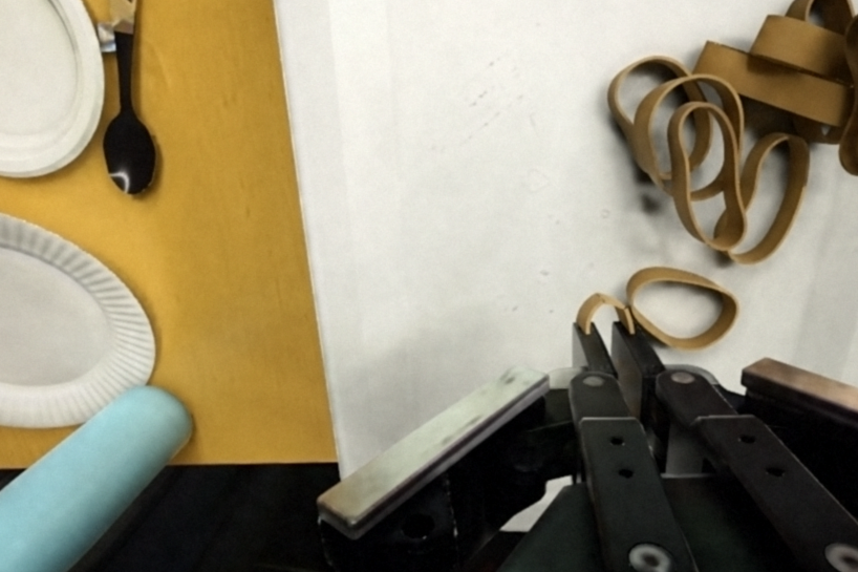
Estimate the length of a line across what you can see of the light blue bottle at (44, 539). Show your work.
Actual span ≈ 6.8 cm
Endpoints: (0, 491), (70, 567)
Apparent span = √((70 − 0)² + (567 − 491)²) = 103 px
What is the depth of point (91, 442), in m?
0.38
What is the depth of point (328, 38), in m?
0.20
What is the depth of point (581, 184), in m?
0.22
